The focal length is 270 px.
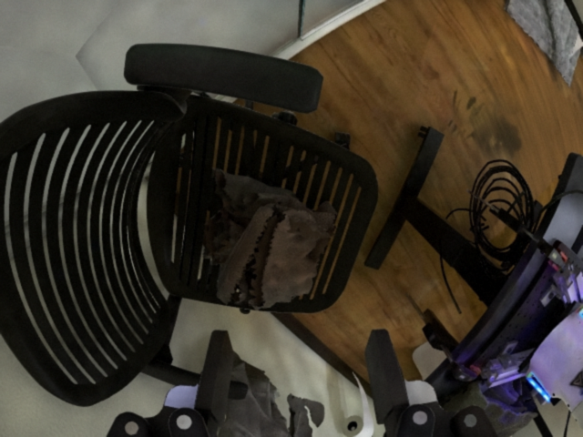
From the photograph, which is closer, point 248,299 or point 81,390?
point 81,390

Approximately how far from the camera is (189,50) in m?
0.233

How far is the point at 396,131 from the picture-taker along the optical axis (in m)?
0.937

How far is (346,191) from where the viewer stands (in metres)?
1.026

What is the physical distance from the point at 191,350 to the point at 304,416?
1.316ft

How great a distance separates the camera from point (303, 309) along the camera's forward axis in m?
0.618

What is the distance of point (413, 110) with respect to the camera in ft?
2.969

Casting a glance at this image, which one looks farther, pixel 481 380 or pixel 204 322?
pixel 204 322

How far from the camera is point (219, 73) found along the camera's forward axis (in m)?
0.243

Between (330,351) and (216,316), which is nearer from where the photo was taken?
(216,316)

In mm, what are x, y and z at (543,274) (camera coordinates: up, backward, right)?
(-90, -287, 404)

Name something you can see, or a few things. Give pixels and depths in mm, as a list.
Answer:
- brown towel (252, 238): 395 mm
- toilet roll (362, 426): 838 mm
- black chair (177, 77): 244 mm

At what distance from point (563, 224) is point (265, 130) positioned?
1.822ft

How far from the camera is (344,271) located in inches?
23.41

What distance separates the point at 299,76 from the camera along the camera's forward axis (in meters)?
0.245

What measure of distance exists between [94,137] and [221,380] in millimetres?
274

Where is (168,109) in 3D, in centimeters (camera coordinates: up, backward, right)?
(13.8, -29.5, -15.5)

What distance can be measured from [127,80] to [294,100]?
202mm
